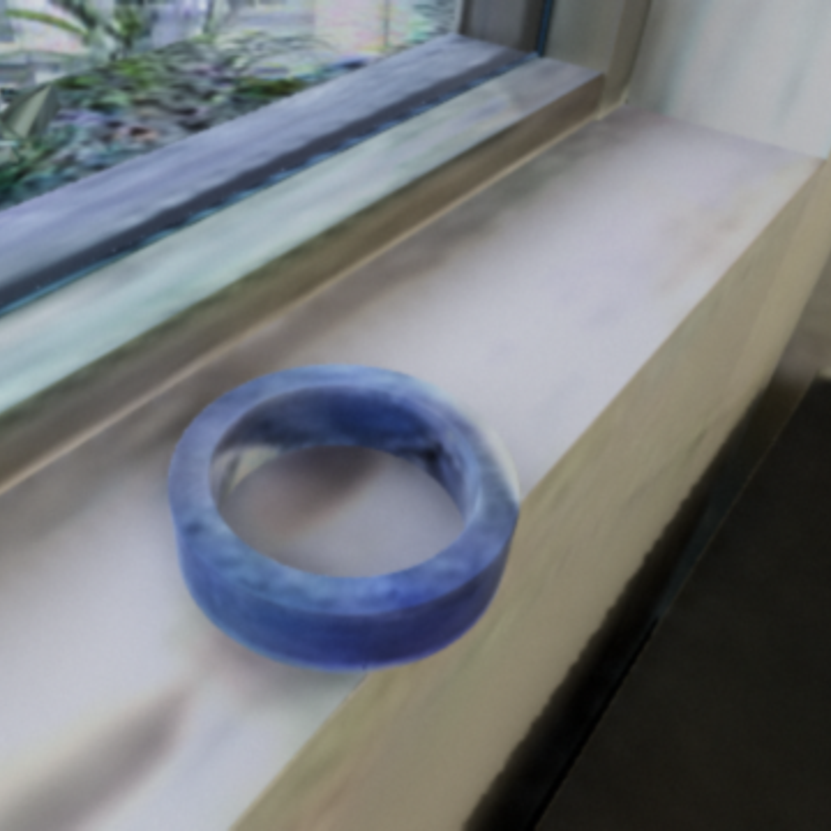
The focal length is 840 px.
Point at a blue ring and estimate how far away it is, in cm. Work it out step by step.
Pixel: (264, 587)
Edge pixels: (170, 519), (519, 519)
Apparent size = 519 - 170 = 349 px
Real size ≈ 9.6 cm
Depth = focal length * real size / apparent size = 840 * 9.6 / 349 = 23.1 cm
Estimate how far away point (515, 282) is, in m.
0.38
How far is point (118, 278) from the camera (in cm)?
31.2
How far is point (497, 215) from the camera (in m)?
0.42
